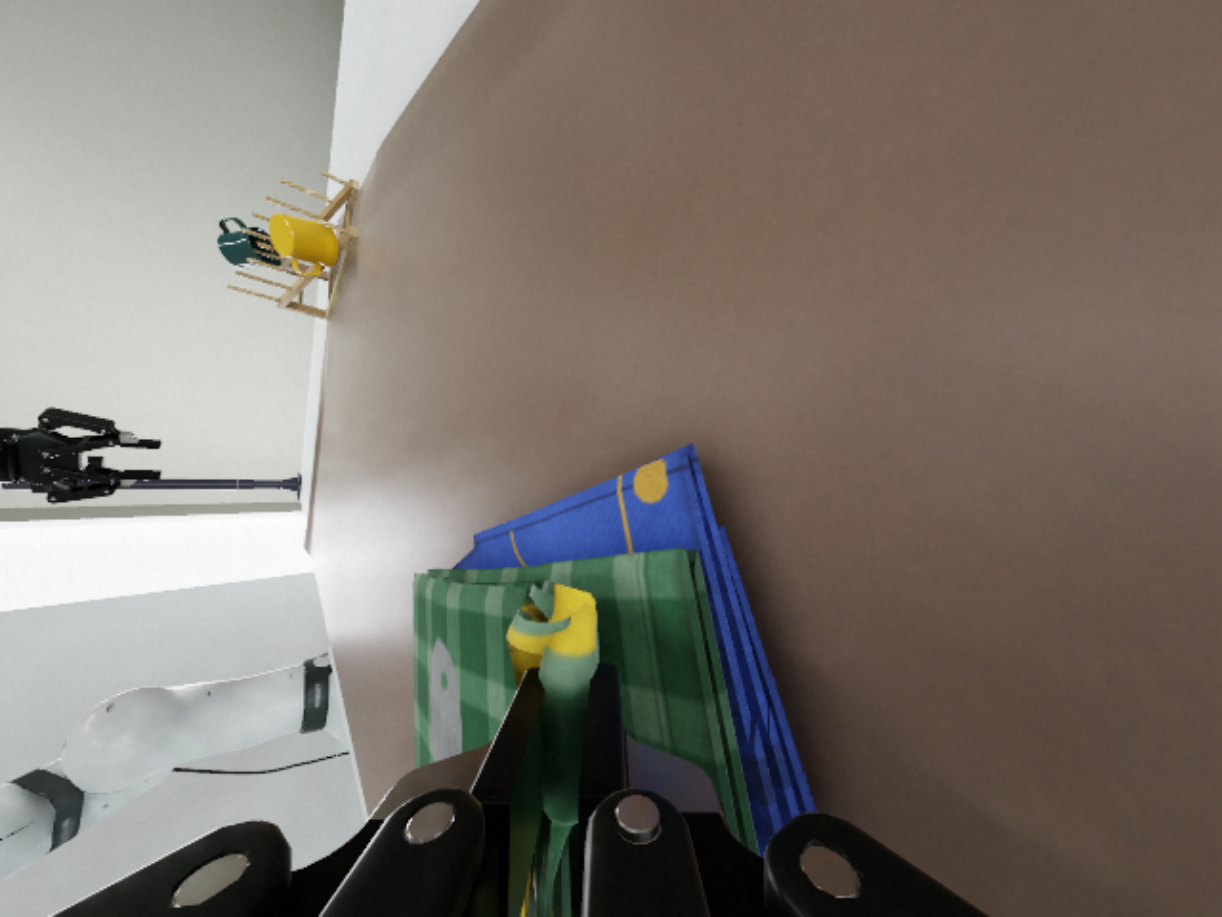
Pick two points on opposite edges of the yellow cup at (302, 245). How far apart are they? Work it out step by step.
Real size ~ 9.0 cm
Edge pixels: (297, 273), (307, 220)
Apparent size = sqrt((307 - 297)**2 + (273 - 220)**2) = 54 px
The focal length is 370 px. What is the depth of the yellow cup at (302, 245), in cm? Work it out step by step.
Distance = focal length * real size / apparent size = 370 * 9.0 / 54 = 61.7 cm
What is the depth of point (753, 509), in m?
0.119
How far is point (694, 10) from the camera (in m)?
0.147
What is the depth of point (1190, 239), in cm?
6.5
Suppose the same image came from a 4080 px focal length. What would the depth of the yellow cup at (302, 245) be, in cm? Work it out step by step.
Distance = focal length * real size / apparent size = 4080 * 9.0 / 54 = 680.0 cm
